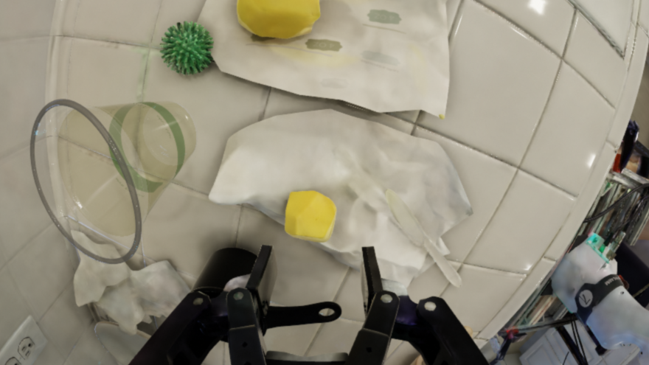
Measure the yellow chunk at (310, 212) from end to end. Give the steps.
True size ≈ 3.4 cm
Endpoints: (306, 240), (314, 191)
Apparent size = sqrt((314 - 306)^2 + (240 - 191)^2) = 50 px
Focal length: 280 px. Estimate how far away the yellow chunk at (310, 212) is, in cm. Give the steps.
Distance from the camera = focal length * true size / apparent size = 280 * 3.4 / 50 = 19.0 cm
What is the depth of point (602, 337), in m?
0.281
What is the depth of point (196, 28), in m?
0.148
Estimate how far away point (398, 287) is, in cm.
12.3
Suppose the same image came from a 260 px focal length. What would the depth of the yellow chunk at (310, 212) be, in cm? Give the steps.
Distance from the camera = focal length * true size / apparent size = 260 * 3.4 / 50 = 17.7 cm
